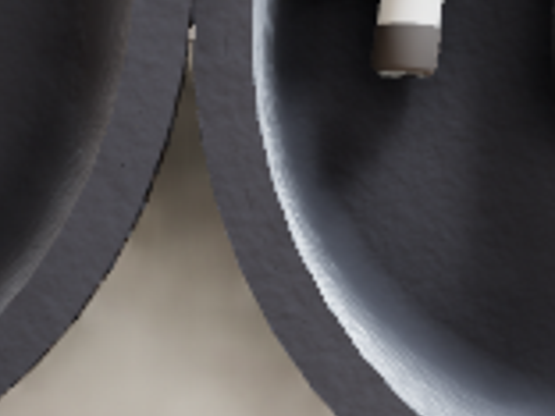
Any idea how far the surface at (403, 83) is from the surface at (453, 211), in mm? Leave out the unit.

22

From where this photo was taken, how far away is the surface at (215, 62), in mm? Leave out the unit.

126

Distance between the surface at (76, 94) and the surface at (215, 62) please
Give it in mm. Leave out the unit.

42

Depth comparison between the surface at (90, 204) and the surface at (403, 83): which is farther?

surface at (403, 83)

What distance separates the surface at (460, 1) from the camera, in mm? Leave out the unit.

173

